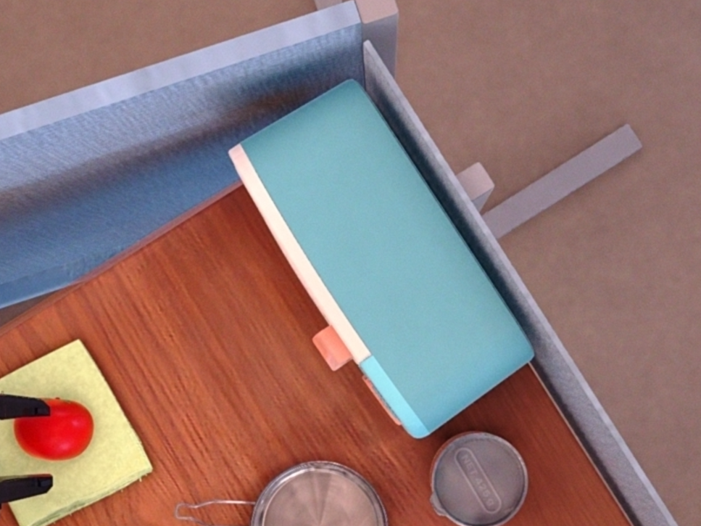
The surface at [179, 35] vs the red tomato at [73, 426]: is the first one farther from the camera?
yes
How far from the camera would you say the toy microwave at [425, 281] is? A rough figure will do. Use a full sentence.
From the lens, the toy microwave at [425, 281] is about 5 ft away.
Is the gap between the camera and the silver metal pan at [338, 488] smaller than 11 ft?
yes
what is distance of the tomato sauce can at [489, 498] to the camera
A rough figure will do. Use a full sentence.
From the look of it, the tomato sauce can at [489, 498] is 5 ft from the camera.
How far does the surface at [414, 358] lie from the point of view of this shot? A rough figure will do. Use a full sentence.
The surface at [414, 358] appears at a camera distance of 5 ft.
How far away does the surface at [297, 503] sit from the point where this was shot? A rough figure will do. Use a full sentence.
From where the picture was taken, the surface at [297, 503] is about 5 ft away.
